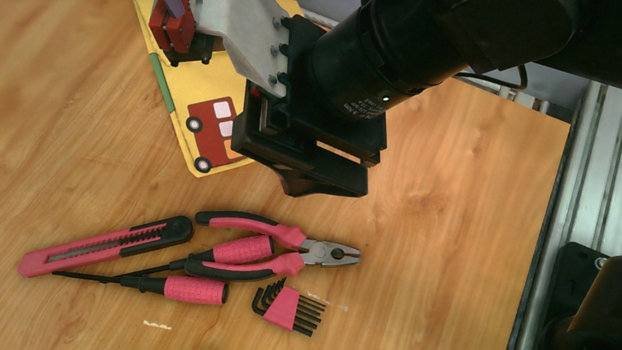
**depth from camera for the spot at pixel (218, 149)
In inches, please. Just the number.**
20.4

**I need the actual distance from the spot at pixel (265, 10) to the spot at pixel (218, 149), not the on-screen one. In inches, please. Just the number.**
10.0

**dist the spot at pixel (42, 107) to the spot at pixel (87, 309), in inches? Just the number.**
8.9

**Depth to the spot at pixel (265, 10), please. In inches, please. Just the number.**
11.1

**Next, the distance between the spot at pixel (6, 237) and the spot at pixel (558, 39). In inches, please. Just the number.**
19.6

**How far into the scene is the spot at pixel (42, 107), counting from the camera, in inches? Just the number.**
21.2

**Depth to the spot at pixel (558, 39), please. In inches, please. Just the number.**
6.5

